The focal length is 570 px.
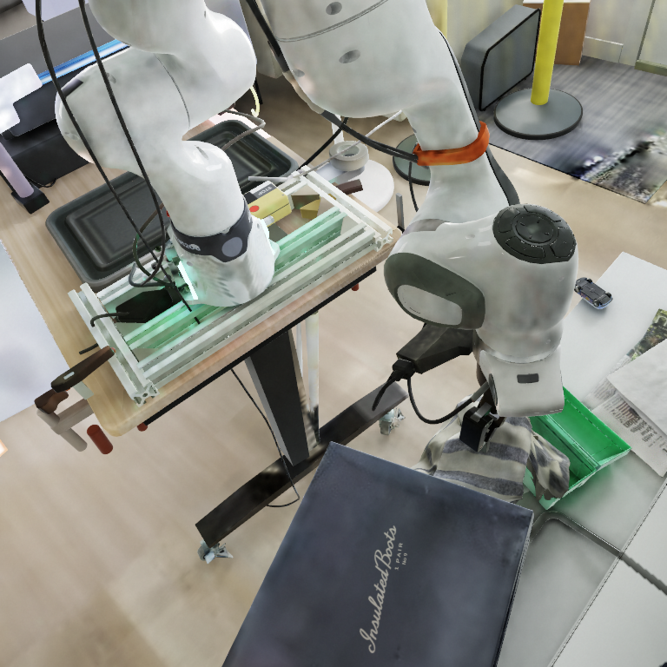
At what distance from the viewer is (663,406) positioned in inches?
33.28

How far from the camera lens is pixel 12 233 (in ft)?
4.002

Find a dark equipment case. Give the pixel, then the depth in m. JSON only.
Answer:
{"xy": [500, 49], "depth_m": 2.259}

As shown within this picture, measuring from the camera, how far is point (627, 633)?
36.3 cm

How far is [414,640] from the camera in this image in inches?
24.22

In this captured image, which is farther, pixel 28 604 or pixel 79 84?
pixel 28 604

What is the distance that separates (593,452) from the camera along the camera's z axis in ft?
2.762

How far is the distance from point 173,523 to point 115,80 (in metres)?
1.200

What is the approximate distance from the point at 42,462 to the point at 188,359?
3.485ft

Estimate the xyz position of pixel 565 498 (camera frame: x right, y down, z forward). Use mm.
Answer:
(331, 234, 812)

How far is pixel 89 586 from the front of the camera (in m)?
1.447

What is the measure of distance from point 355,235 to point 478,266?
52.1 cm

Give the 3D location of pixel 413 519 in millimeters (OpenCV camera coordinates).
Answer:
(98, 226, 692)

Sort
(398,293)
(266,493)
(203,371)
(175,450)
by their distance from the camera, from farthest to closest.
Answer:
(175,450) → (266,493) → (203,371) → (398,293)

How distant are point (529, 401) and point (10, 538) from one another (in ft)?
5.090

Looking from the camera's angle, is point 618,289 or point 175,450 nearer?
point 618,289

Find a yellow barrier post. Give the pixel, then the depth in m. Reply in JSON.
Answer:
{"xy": [532, 107], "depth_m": 2.282}

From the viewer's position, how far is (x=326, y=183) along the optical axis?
3.617 feet

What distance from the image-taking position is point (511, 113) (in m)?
2.311
